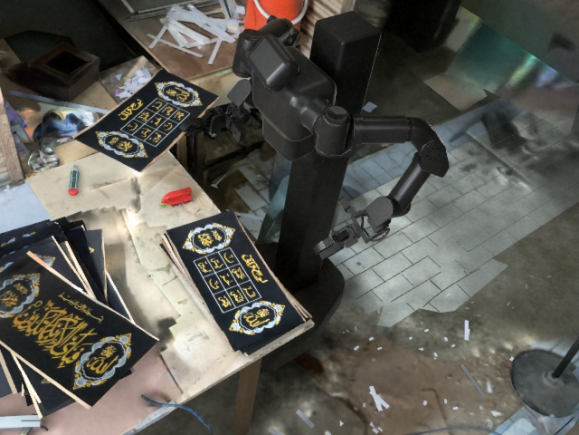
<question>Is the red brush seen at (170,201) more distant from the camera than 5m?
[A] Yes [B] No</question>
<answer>[B]</answer>
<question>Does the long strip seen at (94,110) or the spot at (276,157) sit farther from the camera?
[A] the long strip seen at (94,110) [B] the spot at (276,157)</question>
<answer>[B]</answer>
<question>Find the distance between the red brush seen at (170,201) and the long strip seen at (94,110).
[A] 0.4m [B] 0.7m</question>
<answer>[B]</answer>
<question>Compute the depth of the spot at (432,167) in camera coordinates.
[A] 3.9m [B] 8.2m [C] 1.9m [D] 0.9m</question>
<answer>[C]</answer>
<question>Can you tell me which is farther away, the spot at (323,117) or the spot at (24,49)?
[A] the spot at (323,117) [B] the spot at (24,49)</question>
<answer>[B]</answer>
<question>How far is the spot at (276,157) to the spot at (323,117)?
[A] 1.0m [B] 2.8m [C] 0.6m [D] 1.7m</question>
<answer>[D]</answer>
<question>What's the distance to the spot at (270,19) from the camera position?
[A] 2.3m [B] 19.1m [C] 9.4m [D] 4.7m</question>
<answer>[A]</answer>
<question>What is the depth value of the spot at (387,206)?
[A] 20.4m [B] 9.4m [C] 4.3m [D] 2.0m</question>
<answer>[D]</answer>
